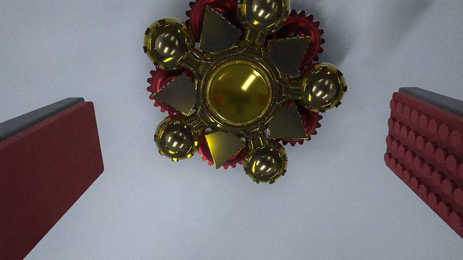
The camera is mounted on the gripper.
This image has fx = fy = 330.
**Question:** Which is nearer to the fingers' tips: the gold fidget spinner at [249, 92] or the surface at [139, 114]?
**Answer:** the gold fidget spinner at [249, 92]

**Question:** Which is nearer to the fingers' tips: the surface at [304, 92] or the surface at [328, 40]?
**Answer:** the surface at [304, 92]

